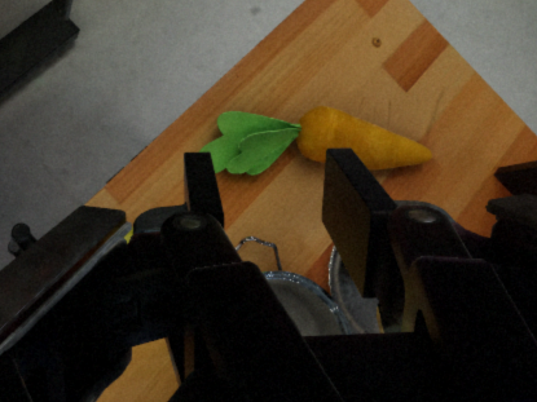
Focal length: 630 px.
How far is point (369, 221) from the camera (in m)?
0.132
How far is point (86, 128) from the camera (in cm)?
100.3
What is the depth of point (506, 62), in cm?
127.9
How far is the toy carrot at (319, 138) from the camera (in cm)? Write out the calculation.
Real size ≈ 14.1 cm
Edges: (204, 144), (399, 135)
Size in pixels = √((399 - 204)² + (144 - 135)²) = 195 px
Distance from the camera = focal length × real size / size in pixels = 630 × 14.1 / 195 = 45.6 cm
